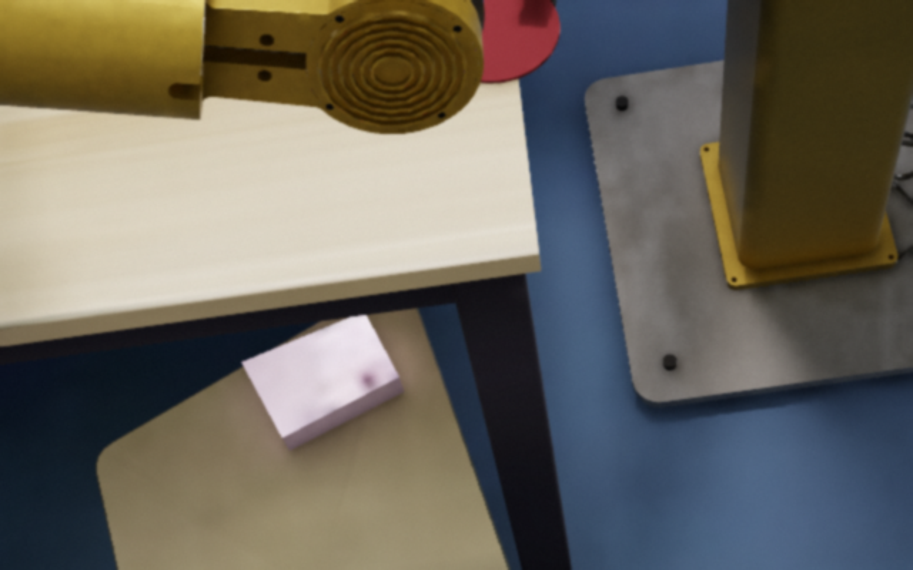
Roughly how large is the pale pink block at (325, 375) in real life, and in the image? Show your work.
True span: about 11.2 cm
Edges: (265, 406), (383, 346)
Apparent span = sqrt((383 - 265)^2 + (406 - 346)^2) = 132 px
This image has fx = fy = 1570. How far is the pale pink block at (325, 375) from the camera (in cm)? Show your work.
Distance from the camera = focal length * true span / apparent span = 1570 * 11.2 / 132 = 133.2 cm
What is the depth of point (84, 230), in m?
1.094
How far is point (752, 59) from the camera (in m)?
1.480
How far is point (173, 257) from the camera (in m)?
1.075
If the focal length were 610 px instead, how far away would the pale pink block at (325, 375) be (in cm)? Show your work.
Distance from the camera = focal length * true span / apparent span = 610 * 11.2 / 132 = 51.8 cm
